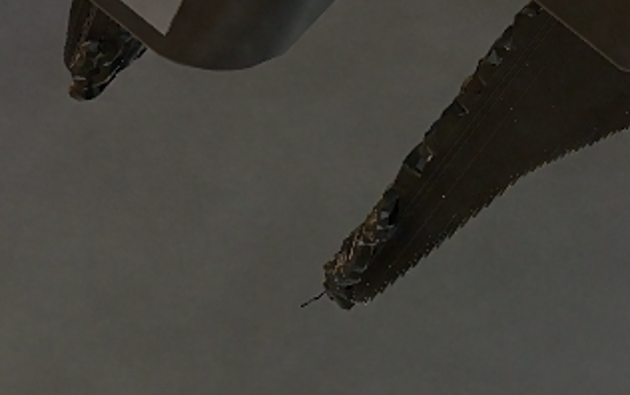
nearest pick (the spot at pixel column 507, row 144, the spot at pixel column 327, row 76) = The spot at pixel column 507, row 144.
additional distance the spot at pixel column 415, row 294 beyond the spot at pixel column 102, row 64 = 21.4cm.
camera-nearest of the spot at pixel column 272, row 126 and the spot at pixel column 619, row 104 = The spot at pixel column 619, row 104.
